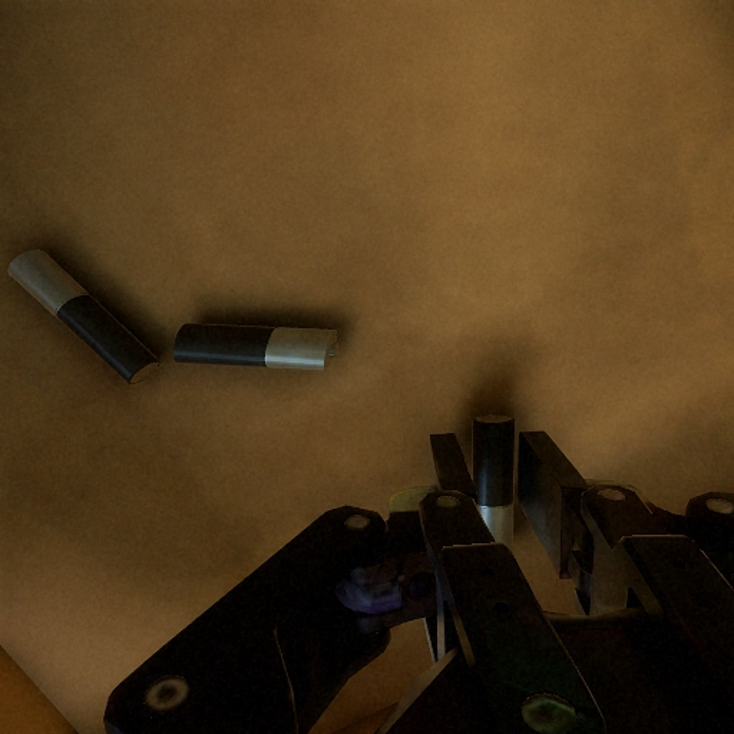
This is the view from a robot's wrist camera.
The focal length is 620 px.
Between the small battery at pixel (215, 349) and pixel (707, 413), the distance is 13.9 cm.
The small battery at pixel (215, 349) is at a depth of 16.4 cm.
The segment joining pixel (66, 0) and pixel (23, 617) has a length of 18.0 cm.
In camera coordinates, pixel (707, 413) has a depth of 17.8 cm.
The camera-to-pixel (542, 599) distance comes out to 19.6 cm.
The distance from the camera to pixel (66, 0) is 15.1 cm.
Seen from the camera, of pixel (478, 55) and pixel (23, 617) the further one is pixel (23, 617).
